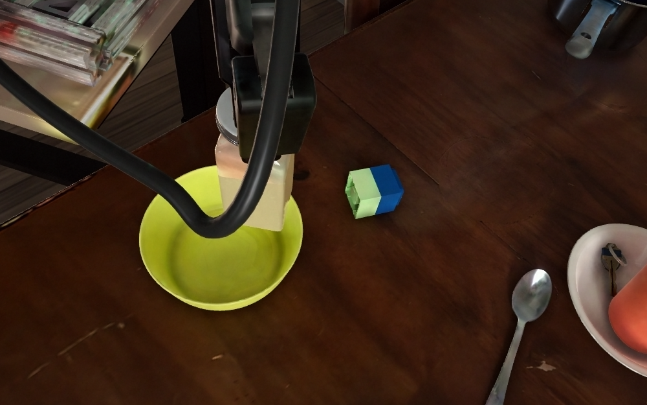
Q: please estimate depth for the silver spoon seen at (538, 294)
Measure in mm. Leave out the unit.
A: 423
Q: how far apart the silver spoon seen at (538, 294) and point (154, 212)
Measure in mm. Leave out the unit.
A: 326
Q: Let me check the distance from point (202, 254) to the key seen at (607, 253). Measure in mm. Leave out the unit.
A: 356
